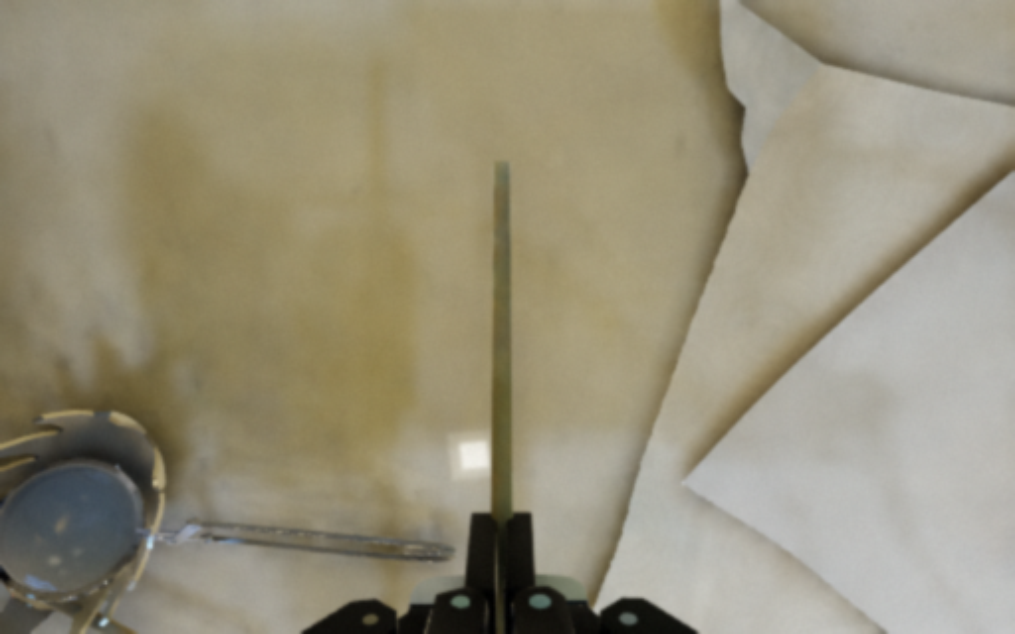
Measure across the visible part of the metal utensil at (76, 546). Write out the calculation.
Actual size ≈ 4.5 cm
Endpoints: (76, 459), (76, 597)
Apparent size = 597 − 459 = 138 px
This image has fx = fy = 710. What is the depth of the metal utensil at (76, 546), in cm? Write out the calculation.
Depth = focal length × actual size ÷ apparent size = 710 × 4.5 ÷ 138 = 23.2 cm
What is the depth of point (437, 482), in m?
0.261
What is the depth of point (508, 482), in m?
0.186
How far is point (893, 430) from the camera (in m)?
0.244
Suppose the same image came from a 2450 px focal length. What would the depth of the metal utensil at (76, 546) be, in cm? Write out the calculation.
Depth = focal length × actual size ÷ apparent size = 2450 × 4.5 ÷ 138 = 79.9 cm
